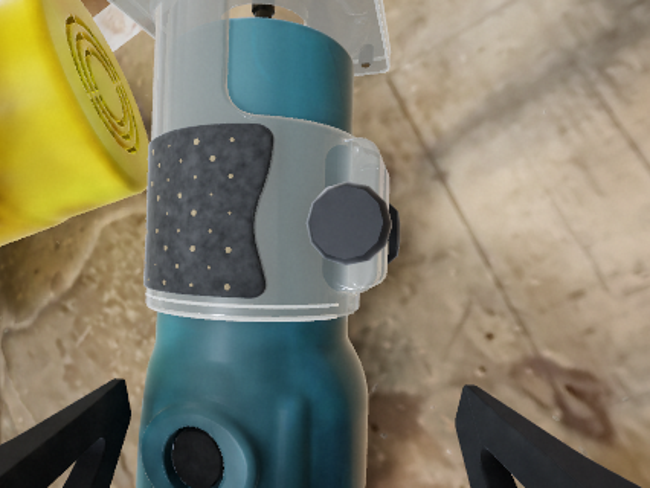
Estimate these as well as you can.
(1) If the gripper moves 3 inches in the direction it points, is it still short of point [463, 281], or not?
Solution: No.
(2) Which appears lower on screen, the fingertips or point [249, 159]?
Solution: The fingertips.
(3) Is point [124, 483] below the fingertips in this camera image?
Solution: Yes.
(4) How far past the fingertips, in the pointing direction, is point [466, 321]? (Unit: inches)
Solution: 1.7 inches.
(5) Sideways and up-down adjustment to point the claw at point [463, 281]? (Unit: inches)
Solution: 2.4 inches right, 0.4 inches up.
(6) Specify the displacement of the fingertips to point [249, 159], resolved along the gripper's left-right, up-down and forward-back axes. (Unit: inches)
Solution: 0.4 inches left, 2.4 inches up, 0.6 inches forward.
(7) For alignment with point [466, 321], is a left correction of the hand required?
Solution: No.
